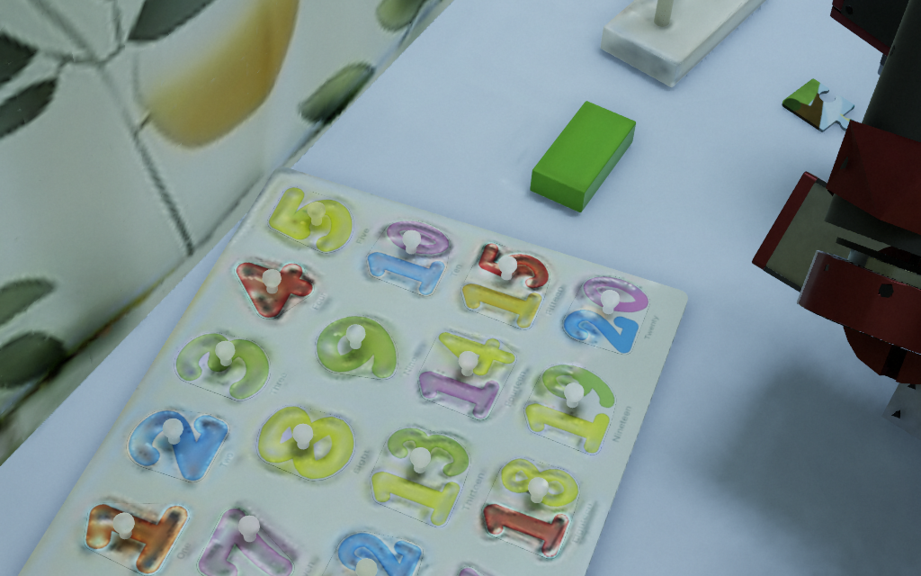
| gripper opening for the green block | 3.2 centimeters |
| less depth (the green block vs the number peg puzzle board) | the number peg puzzle board |
